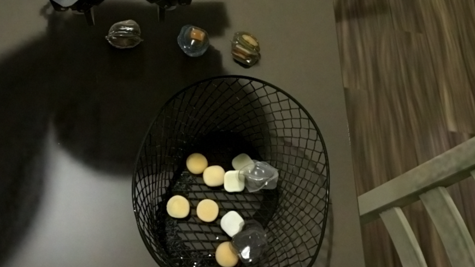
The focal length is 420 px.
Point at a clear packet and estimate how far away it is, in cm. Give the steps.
Position in the image: (131, 39)
Endpoints: (108, 40), (139, 29)
Size in the image = √((139 − 108)² + (40 − 29)²) = 33 px
True size ≈ 4.0 cm
Distance from the camera = focal length × true size / size in the image = 420 × 4.0 / 33 = 50.9 cm
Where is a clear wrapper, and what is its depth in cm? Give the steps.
Position in the image: (254, 245)
Endpoints: (235, 255), (262, 227)
Size in the image = √((262 − 235)² + (255 − 227)²) = 39 px
True size ≈ 4.1 cm
Distance from the camera = focal length × true size / size in the image = 420 × 4.1 / 39 = 44.2 cm
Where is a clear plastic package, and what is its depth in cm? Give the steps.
Position in the image: (241, 51)
Endpoints: (244, 31), (244, 63)
Size in the image = 63 − 31 = 32 px
True size ≈ 4.2 cm
Distance from the camera = focal length × true size / size in the image = 420 × 4.2 / 32 = 55.1 cm
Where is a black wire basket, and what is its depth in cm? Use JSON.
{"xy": [230, 137], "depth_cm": 49.5}
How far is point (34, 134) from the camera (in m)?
0.461
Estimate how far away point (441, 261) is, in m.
1.401
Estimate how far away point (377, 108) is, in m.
1.637
